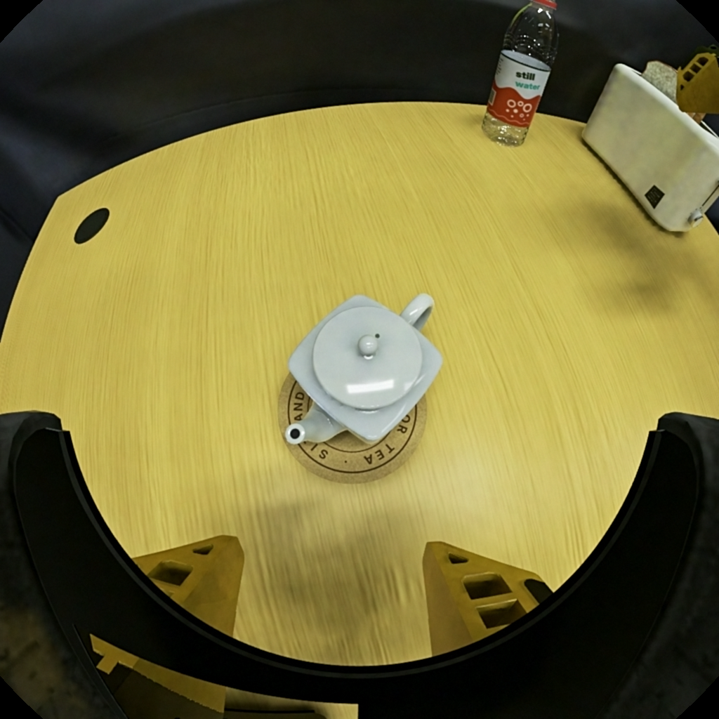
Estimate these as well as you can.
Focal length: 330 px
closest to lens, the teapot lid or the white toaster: teapot lid
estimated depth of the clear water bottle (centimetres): 28.9
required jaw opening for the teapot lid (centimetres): 5.1
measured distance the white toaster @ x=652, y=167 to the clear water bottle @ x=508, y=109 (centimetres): 22.1
